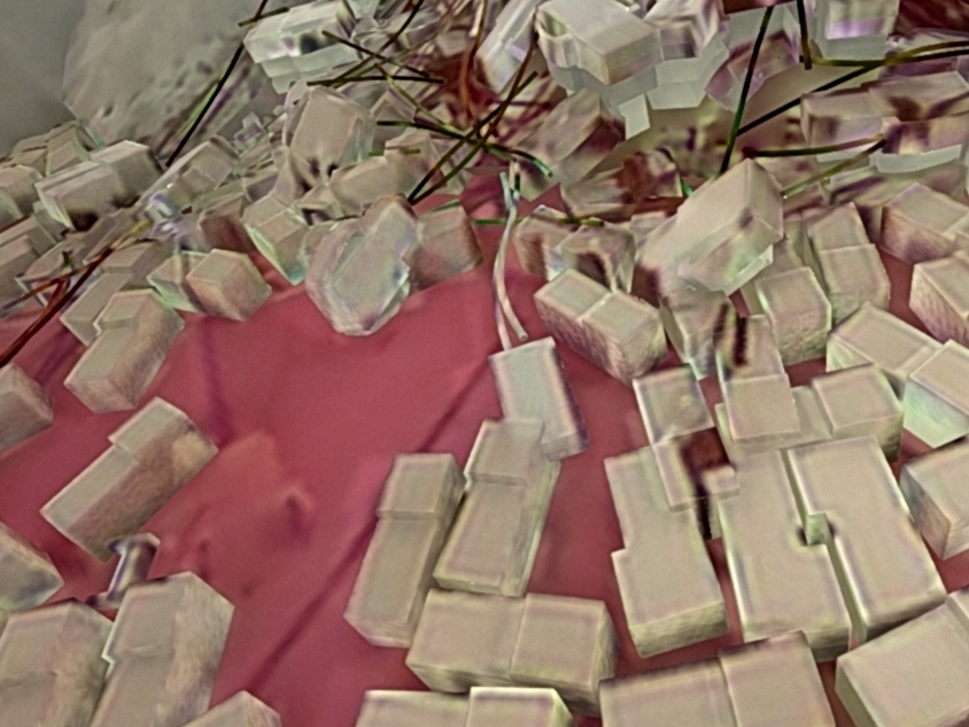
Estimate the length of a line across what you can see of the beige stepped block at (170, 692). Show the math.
Actual size ≈ 1.4 cm
Edge pixels: (106, 675), (208, 703)
Size in pixels = sqrt((208 - 106)^2 + (703 - 675)^2) = 106 px
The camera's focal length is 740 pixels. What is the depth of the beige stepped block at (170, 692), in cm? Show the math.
Depth = focal length * actual size / size in pixels = 740 * 1.4 / 106 = 9.8 cm
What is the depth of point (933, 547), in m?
0.097
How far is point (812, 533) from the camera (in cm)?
9.7
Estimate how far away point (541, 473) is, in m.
0.110
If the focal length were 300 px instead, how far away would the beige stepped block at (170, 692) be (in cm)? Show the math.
Depth = focal length * actual size / size in pixels = 300 * 1.4 / 106 = 4.0 cm
